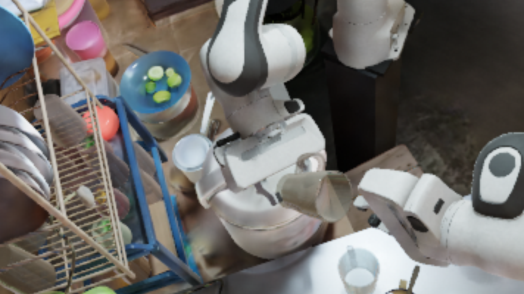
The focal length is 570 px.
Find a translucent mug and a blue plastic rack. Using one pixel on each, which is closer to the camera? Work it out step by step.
Translucent mug: at (303, 193), depth ≈ 89.6 cm
Blue plastic rack: at (178, 269), depth ≈ 120.6 cm
Depths: 89.6 < 120.6
Closer to the camera: translucent mug
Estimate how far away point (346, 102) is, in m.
1.551
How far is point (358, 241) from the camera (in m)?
1.220
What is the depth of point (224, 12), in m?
0.828
